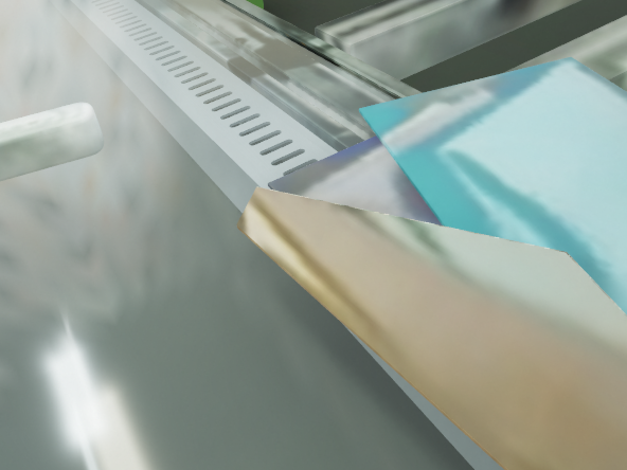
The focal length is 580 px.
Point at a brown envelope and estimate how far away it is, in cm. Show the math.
Location: (515, 330)
Endpoints: (416, 390), (546, 247)
Size in pixels = √((546 − 416)² + (390 − 247)²) = 193 px
Actual size ≈ 5.3 cm
Distance from the camera = focal length × actual size / size in pixels = 580 × 5.3 / 193 = 15.9 cm
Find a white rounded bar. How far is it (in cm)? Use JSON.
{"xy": [51, 144], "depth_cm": 27.7}
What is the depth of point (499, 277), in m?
0.151
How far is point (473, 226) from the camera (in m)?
0.204
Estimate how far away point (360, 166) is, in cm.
24.4
